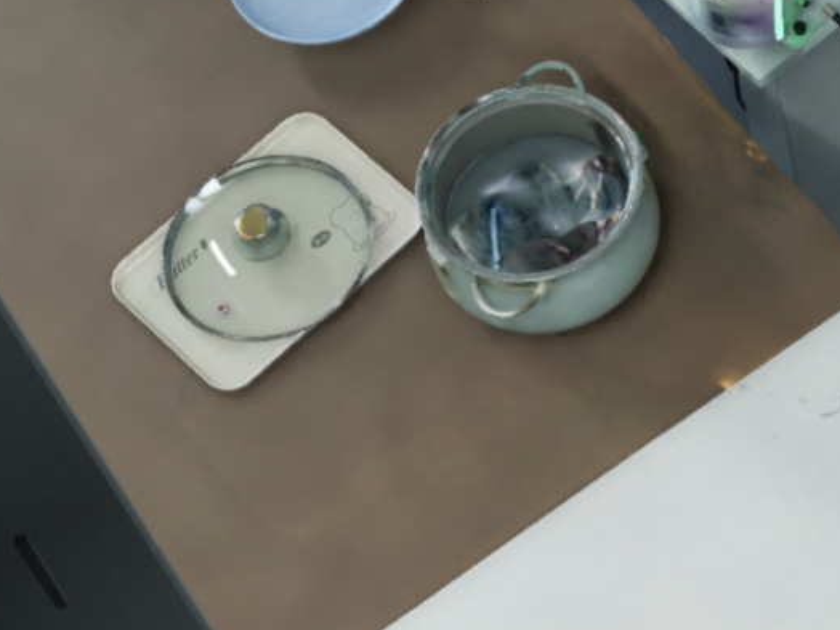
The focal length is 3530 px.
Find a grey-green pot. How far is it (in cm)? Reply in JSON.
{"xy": [475, 290], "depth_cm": 362.6}
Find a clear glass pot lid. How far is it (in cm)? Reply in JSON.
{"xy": [292, 254], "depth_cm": 378.5}
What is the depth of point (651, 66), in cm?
388.4
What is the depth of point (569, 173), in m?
3.751
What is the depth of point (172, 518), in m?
3.702
